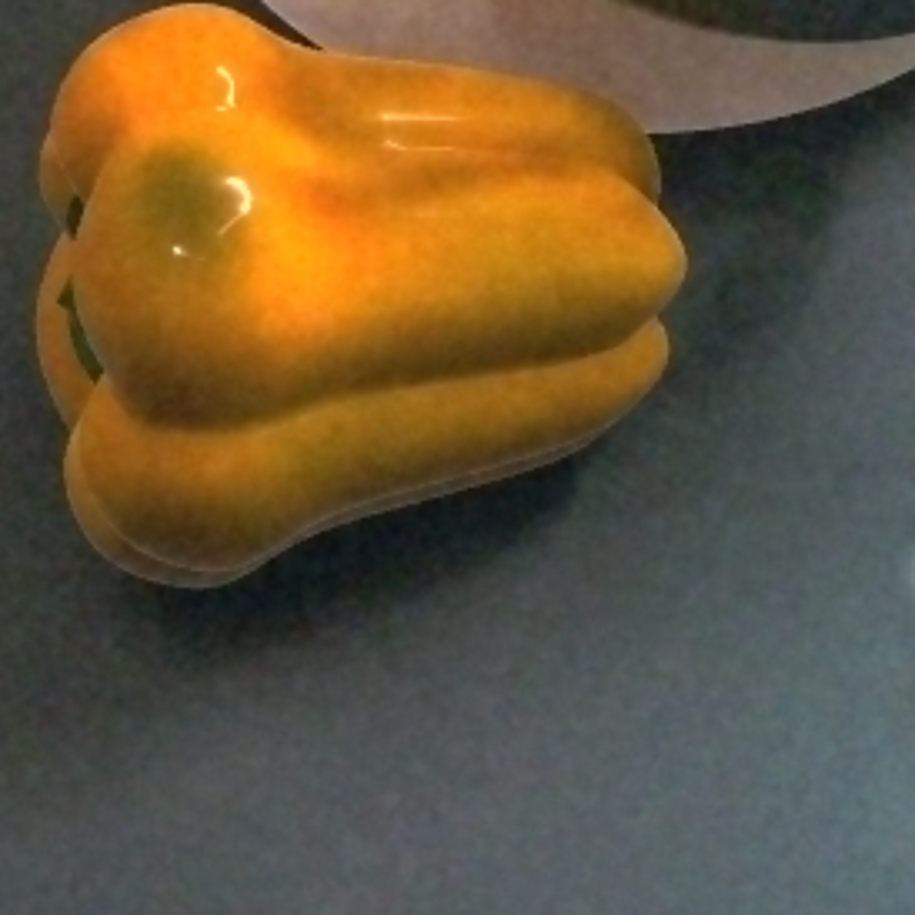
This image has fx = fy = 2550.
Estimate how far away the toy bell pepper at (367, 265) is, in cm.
22.8
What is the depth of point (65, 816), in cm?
22.7
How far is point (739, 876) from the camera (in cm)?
21.8
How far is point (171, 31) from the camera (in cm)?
22.1
